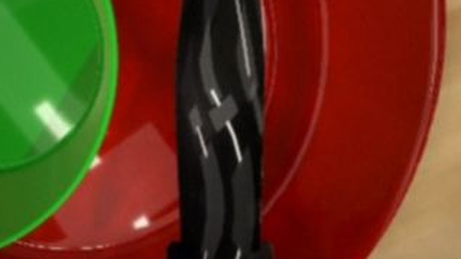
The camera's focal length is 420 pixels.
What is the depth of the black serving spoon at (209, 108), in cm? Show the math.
Actual span ≈ 1.8 cm
Opposite edges: (174, 108), (264, 108)
Span in the image = 264 - 174 = 90 px
Distance = focal length * actual span / span in the image = 420 * 1.8 / 90 = 8.4 cm
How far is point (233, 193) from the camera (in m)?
0.090
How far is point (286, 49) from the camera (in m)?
0.154
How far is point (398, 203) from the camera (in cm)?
14.1
